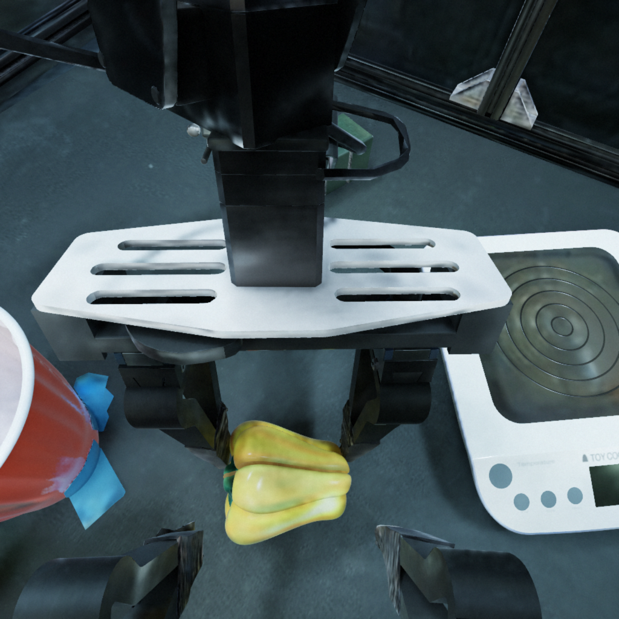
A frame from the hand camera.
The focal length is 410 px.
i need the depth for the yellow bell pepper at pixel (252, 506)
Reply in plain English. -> Approximately 172 millimetres.
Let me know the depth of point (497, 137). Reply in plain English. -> Maybe 377 millimetres.
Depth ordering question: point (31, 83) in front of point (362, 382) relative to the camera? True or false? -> False
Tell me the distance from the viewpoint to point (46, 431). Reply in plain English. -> 174 millimetres.
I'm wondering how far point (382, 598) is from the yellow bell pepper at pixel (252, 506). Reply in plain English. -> approx 105 millimetres
